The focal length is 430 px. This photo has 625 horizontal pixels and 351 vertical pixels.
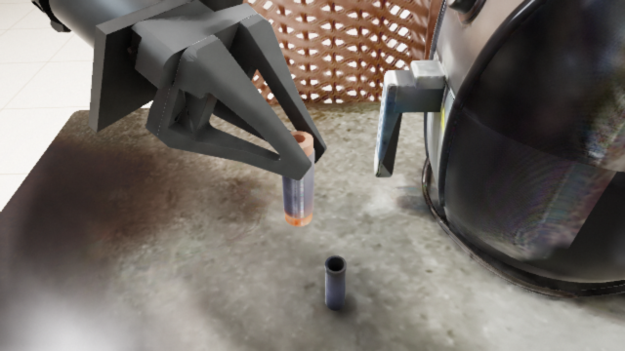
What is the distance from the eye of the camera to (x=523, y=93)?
0.289m

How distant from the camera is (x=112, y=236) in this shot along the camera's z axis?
454 mm

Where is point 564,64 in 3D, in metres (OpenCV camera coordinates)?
(0.157, -0.069, 0.264)

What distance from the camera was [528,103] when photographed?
28.9 centimetres

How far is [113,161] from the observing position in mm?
548

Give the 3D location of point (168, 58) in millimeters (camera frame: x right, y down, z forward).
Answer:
(-61, -50, 182)

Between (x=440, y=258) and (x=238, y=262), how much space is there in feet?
0.655

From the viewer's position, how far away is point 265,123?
0.204 meters

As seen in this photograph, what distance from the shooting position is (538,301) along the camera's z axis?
15.01 inches

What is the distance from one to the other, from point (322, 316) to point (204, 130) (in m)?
0.221

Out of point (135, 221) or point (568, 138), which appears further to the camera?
point (135, 221)

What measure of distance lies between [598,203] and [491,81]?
11.5 centimetres

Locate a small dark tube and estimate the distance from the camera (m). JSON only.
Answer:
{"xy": [337, 263], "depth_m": 0.359}

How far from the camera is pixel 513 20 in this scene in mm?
274

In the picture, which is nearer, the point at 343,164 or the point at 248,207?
the point at 248,207

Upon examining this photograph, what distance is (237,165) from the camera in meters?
0.534

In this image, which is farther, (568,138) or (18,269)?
(18,269)

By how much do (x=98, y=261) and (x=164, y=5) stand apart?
0.322 metres
